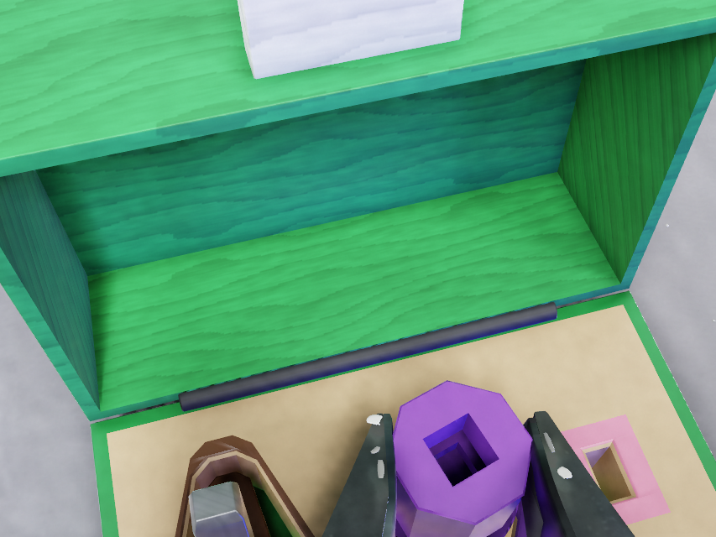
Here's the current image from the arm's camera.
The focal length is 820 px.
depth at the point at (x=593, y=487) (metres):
0.111
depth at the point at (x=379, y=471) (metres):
0.113
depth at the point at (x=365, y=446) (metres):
0.118
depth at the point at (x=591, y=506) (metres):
0.108
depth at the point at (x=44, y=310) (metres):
0.135
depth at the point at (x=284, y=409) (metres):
0.164
